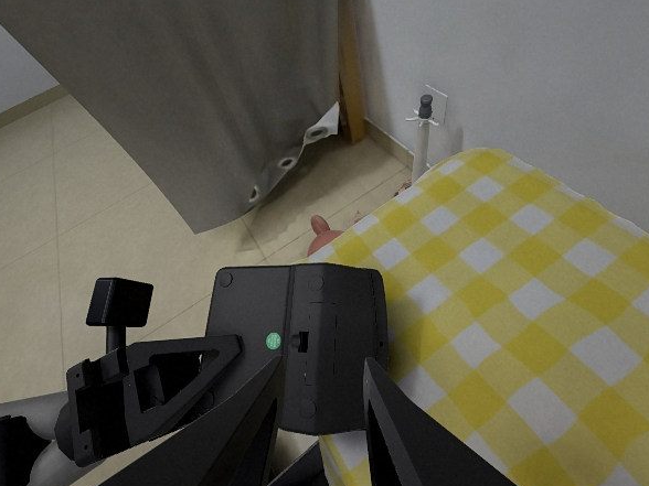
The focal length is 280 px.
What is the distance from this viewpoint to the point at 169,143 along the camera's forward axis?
2.860 ft

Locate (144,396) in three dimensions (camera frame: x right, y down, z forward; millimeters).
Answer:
(-125, 109, 203)

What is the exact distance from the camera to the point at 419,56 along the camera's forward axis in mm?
780

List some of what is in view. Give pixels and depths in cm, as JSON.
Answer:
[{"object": "light grey pole stand", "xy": [419, 170], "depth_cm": 88.7}, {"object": "black battery cover", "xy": [317, 376], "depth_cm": 18.5}]

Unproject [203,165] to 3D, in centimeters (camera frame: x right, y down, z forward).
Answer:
(-37.3, -24.1, 93.4)

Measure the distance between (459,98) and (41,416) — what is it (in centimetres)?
92.5

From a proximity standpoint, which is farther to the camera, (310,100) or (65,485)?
(310,100)

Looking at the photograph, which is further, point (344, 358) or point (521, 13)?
point (521, 13)

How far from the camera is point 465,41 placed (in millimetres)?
634

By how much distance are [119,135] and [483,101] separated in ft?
3.150

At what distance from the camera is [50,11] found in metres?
0.639

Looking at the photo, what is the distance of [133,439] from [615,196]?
80.8 cm

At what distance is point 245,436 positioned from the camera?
0.065m

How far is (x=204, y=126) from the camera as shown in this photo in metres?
0.906

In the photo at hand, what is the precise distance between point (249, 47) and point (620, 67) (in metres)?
0.827

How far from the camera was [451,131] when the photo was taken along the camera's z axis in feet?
2.705

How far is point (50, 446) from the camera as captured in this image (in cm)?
22.1

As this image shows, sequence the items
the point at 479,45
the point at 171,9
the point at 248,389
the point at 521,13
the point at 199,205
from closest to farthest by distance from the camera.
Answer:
the point at 248,389 < the point at 521,13 < the point at 479,45 < the point at 171,9 < the point at 199,205
